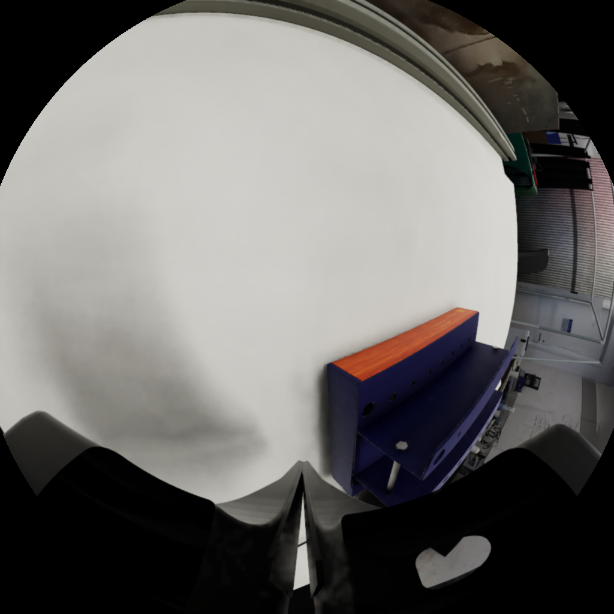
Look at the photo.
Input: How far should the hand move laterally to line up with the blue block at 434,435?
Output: Right by 75mm.
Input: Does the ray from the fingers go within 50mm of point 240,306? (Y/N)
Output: N.
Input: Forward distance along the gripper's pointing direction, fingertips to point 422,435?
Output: ~9mm.
